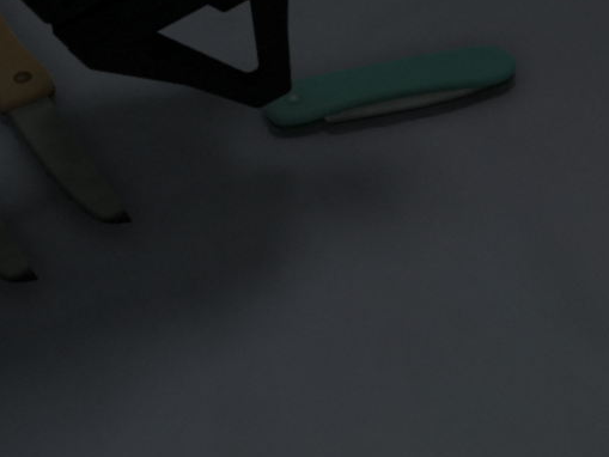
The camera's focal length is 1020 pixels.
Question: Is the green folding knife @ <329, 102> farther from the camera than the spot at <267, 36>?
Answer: yes

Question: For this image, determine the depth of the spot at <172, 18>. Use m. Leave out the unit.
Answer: 0.291

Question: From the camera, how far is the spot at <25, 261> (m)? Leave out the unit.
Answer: 0.344

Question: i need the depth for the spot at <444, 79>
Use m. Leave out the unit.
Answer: 0.388

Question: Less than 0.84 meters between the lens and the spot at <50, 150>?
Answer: yes

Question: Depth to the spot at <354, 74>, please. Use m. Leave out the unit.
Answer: 0.392

